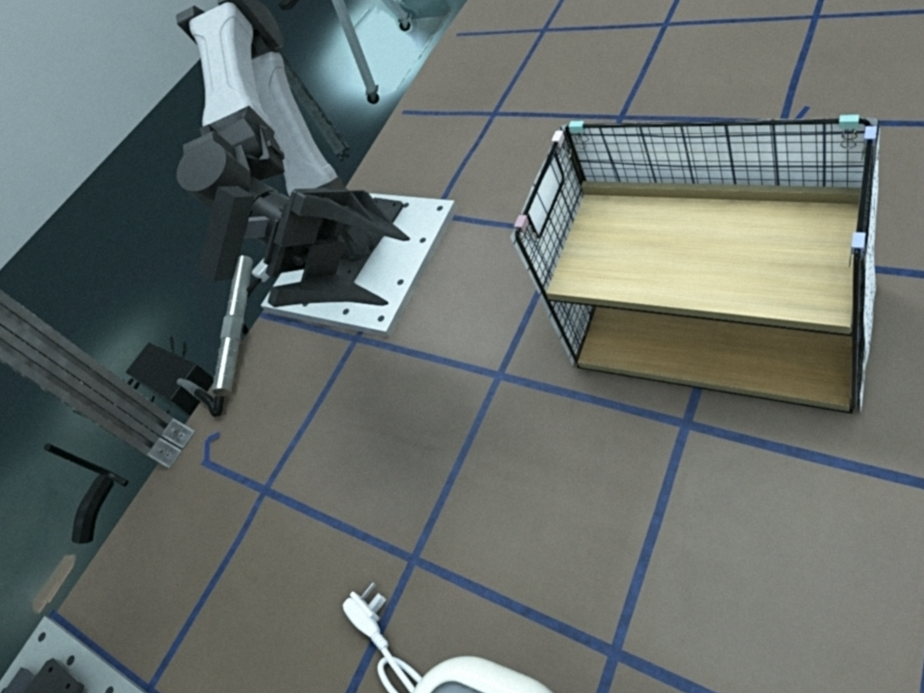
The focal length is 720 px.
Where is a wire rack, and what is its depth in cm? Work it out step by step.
Position in the image: (697, 304)
Opposite edges: (519, 255), (873, 265)
Span in pixels = sqrt((873 - 519)^2 + (265 - 255)^2) = 354 px
True span: about 33.9 cm
Depth = focal length * true span / span in pixels = 720 * 33.9 / 354 = 68.9 cm
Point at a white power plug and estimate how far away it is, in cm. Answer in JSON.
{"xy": [357, 614], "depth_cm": 76.4}
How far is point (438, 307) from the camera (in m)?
1.03
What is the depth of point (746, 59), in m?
1.13
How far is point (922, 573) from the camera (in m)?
0.62
